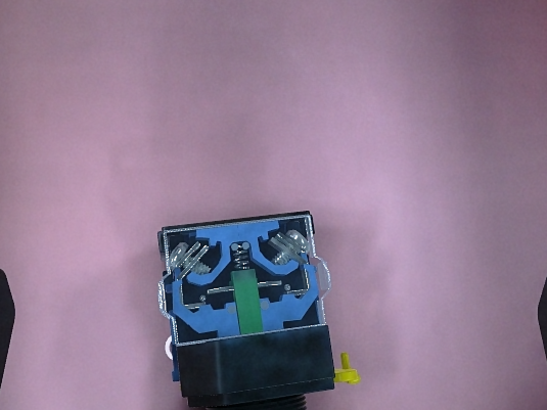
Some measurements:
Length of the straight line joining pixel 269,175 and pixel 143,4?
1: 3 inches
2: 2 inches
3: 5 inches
2

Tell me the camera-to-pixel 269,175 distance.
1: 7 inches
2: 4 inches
1

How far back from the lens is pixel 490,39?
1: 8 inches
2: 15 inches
1

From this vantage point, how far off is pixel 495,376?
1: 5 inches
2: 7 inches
2

